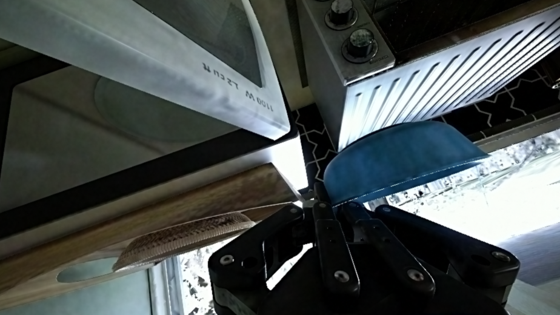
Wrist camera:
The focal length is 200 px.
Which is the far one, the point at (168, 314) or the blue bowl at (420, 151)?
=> the point at (168, 314)
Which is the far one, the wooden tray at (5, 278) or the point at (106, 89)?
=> the point at (106, 89)
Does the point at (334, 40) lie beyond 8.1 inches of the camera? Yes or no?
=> yes
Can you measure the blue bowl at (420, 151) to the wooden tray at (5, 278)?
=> roughly 20.5 inches
